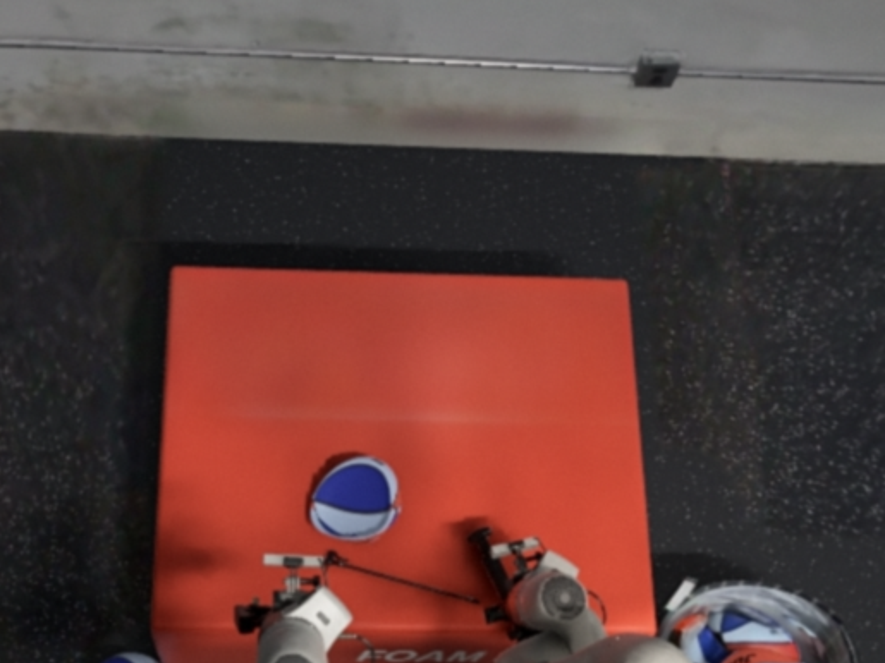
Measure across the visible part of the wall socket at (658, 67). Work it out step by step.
Physical span ≈ 9.3 cm
Edge pixels: (637, 67), (680, 67)
Apparent span = 680 - 637 = 43 px
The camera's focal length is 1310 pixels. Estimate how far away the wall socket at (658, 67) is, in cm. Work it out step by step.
Distance from the camera = focal length × physical span / apparent span = 1310 × 9.3 / 43 = 283.3 cm
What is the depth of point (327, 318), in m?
2.566
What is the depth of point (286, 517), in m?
2.417
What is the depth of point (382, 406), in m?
2.509
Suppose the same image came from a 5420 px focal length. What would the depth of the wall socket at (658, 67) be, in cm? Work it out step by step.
Distance from the camera = focal length × physical span / apparent span = 5420 × 9.3 / 43 = 1172.2 cm
